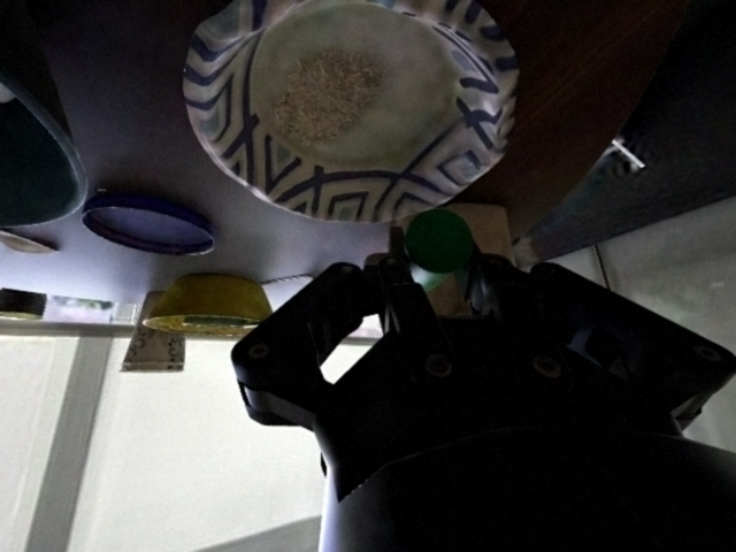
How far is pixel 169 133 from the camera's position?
18.5 centimetres

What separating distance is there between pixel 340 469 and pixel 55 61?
21.1 centimetres

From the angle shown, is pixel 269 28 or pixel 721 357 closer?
pixel 721 357

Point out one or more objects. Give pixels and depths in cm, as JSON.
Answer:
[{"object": "purple lid", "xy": [136, 224], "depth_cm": 28.4}, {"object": "green cylinder", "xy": [446, 250], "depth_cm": 13.0}, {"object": "paper cup", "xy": [133, 367], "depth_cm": 45.0}, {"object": "rice", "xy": [338, 96], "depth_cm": 15.8}]

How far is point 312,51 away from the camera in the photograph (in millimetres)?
139

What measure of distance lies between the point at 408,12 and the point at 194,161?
0.174 meters

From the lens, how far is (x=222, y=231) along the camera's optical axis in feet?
1.010

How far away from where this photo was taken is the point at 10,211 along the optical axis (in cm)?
14.9

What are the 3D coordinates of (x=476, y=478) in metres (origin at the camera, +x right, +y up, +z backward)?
(0.013, -0.023, -0.035)

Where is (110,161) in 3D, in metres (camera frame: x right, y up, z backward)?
(-0.173, 0.077, -0.206)

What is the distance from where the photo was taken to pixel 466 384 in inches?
2.95

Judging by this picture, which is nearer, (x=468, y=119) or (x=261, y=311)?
(x=468, y=119)

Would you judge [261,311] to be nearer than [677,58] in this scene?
Yes

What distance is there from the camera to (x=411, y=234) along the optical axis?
131 millimetres

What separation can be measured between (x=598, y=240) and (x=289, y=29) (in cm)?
129.9

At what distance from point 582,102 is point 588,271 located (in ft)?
4.582

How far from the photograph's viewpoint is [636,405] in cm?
7.1

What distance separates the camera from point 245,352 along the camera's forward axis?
8.3 centimetres
